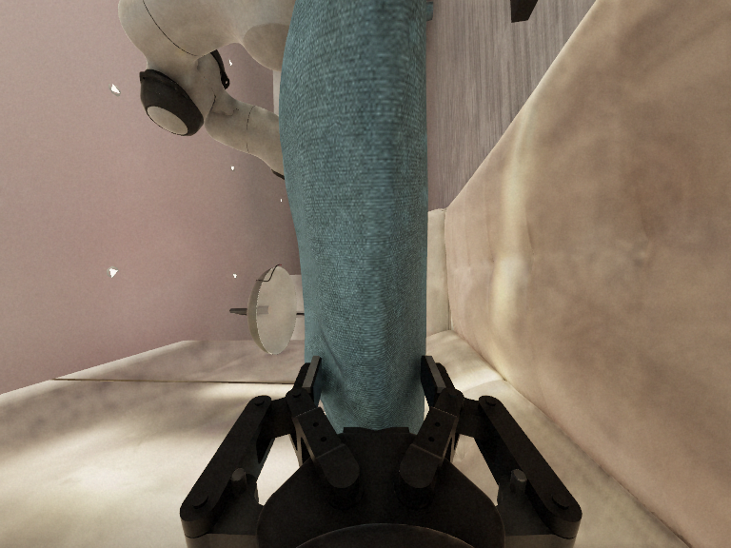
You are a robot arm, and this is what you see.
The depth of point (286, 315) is 53 inches.
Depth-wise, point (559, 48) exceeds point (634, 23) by 28 inches.
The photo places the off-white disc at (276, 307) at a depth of 52 inches.
